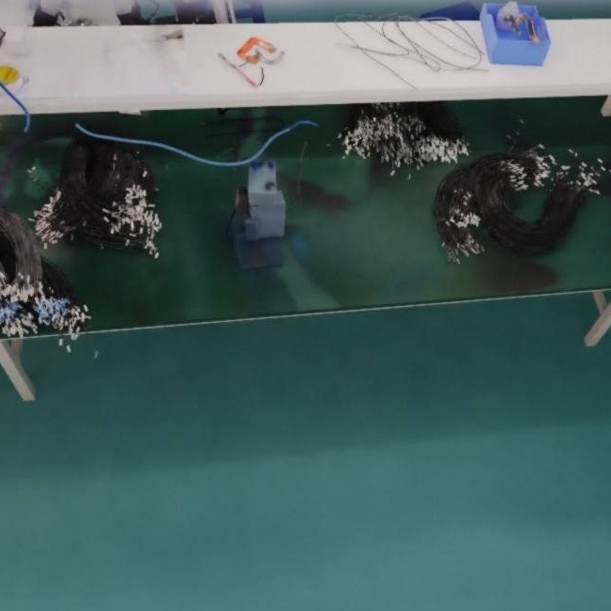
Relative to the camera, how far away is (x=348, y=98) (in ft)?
7.167

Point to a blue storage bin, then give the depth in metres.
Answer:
[529,30], 2.194 metres

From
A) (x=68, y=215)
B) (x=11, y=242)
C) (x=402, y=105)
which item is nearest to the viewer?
(x=11, y=242)

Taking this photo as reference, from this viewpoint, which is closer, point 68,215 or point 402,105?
point 68,215

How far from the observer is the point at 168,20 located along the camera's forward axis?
2.655 meters

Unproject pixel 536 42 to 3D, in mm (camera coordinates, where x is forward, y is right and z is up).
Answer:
(2174, 666, 758)

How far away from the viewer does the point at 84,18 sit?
2.896 metres

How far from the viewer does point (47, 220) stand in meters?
2.325

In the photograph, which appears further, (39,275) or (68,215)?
(68,215)

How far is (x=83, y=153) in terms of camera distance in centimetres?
236.6

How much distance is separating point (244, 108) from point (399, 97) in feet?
2.279

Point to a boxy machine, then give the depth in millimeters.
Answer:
[264, 247], 2388 millimeters

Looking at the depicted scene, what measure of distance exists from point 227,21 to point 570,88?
1047 millimetres

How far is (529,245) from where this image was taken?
2395 mm

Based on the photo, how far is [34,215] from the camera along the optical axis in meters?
2.378

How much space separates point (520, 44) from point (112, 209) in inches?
50.75

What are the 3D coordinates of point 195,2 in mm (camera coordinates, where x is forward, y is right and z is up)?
(2540, -355, 988)

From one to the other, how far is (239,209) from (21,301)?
65.8cm

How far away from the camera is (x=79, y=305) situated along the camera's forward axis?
7.246 feet
